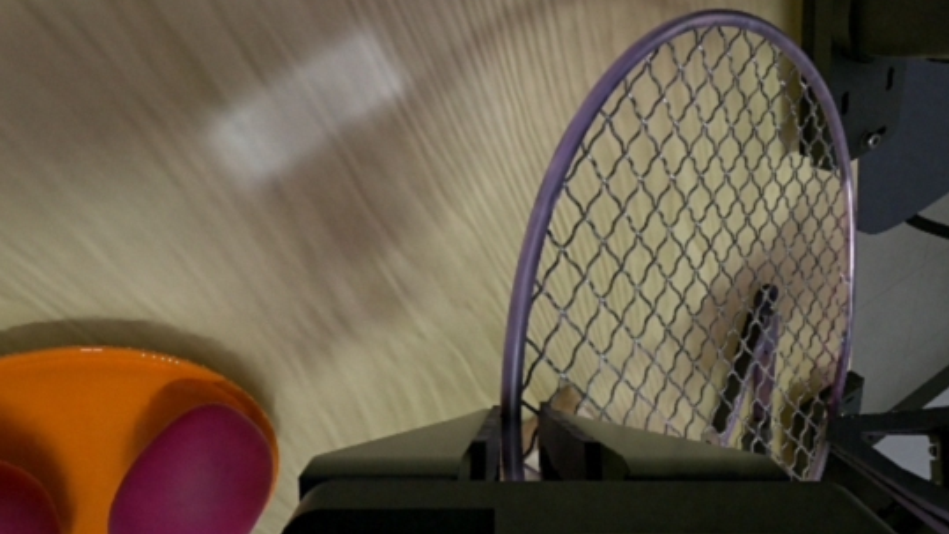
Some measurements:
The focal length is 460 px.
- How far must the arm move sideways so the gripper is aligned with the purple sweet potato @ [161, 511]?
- Something like 13.7 centimetres to the left.
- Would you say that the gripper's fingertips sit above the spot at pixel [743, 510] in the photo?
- Yes.
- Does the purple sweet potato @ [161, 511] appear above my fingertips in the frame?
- No.
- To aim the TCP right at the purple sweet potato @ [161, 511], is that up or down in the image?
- Down, in the camera frame.
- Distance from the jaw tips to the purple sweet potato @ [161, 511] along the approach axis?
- Around 3.8 centimetres forward.
